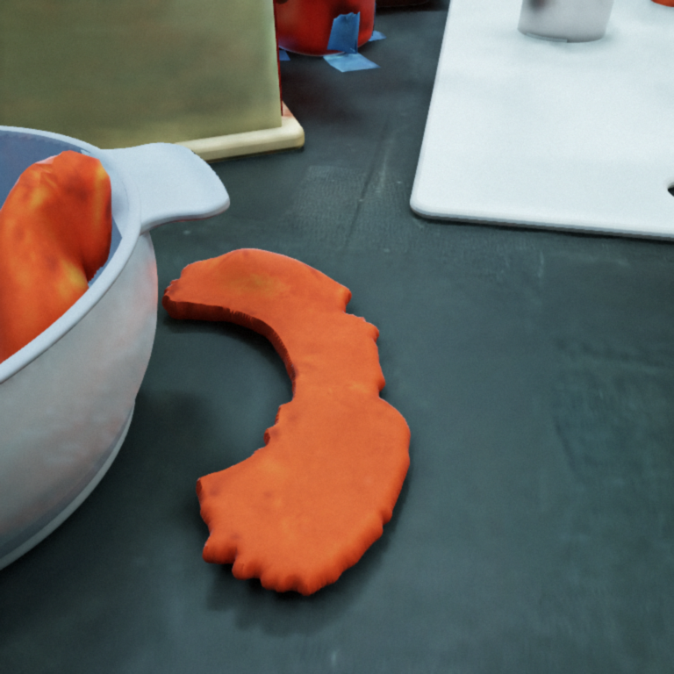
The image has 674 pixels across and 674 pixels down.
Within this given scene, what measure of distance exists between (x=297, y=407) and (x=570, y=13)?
1.116ft

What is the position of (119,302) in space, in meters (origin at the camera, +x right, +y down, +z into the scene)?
(-0.038, -0.006, 0.098)

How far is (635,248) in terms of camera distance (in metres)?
0.197

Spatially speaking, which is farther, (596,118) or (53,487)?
(596,118)

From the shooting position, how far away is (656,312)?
0.562ft

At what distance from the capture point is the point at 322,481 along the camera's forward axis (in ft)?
0.393

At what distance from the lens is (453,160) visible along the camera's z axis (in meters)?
0.237

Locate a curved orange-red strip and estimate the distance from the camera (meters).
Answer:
[283,530], 0.110 meters

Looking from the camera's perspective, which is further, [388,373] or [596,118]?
[596,118]

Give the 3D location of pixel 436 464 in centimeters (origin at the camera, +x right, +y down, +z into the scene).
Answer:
(2.3, 3.0, 13.2)

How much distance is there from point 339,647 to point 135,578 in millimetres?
43

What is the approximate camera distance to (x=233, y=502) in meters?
0.114

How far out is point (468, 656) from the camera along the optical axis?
0.102 metres

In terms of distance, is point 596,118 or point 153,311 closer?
point 153,311

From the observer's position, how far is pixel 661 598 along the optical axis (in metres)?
0.109

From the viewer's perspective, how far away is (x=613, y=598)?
109 millimetres

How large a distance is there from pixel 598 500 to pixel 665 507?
14 mm
